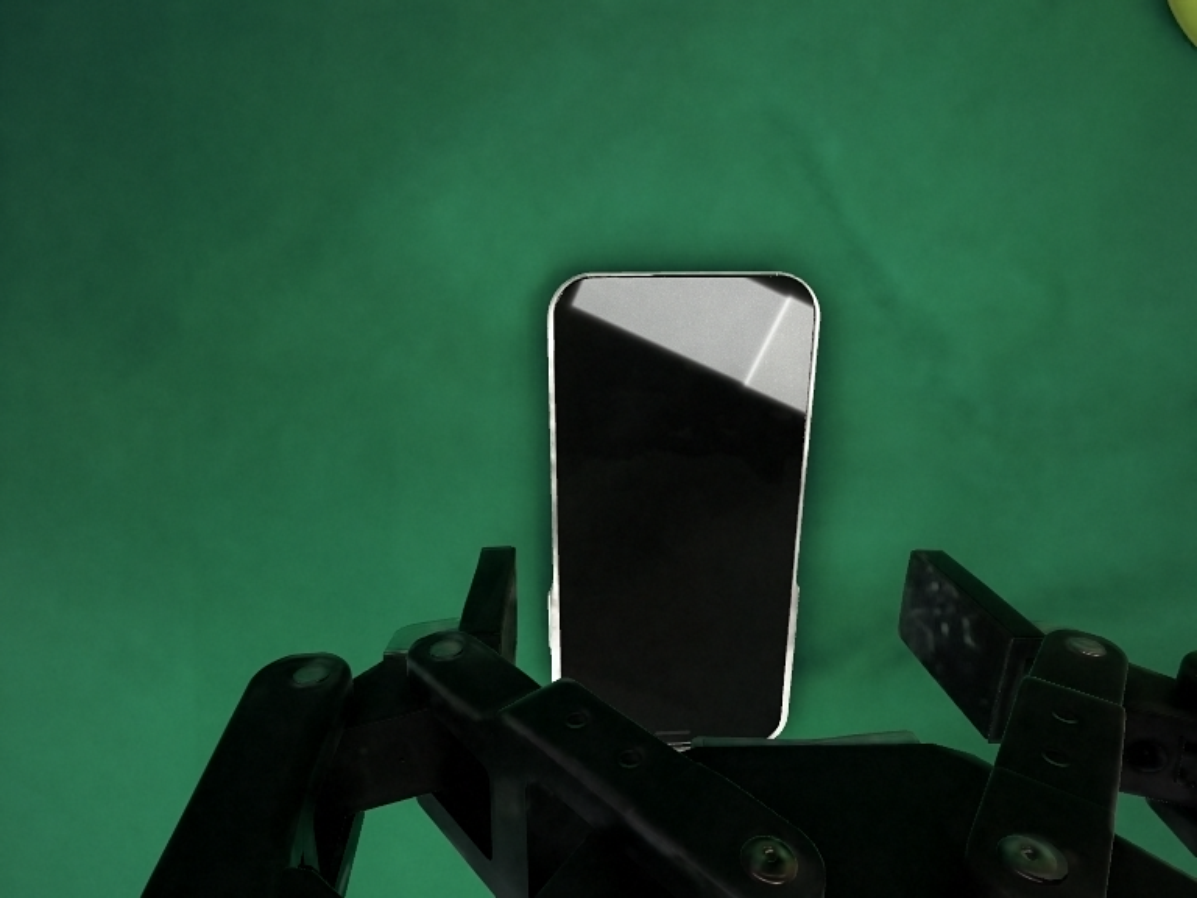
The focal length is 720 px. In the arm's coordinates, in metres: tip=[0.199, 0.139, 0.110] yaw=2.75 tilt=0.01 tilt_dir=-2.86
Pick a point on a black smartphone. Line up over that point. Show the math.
Black smartphone: at (697, 418)
Spot straight below the gripper: (675, 508)
Offset right in the image ~ 0.005 m
Offset up in the image ~ 0.026 m
Image right, in the arm's axes = (cos(yaw), sin(yaw)) = (cos(2.75), sin(2.75)) = (-0.924, 0.382)
Image up, in the arm's axes = (-sin(yaw), cos(yaw)) = (-0.382, -0.924)
Move = offset right * image right + offset up * image up = 0.005 * (-0.924, 0.382) + 0.026 * (-0.382, -0.924) = (-0.015, -0.022) m
Goal = tip + move = (0.199, 0.139) + (-0.015, -0.022) = (0.184, 0.117) m
Distance to move = sqrt((-0.015)**2 + (-0.022)**2) = 0.027 m
Already lined up (within 0.02 m)? 0.027 >= 0.02, so no
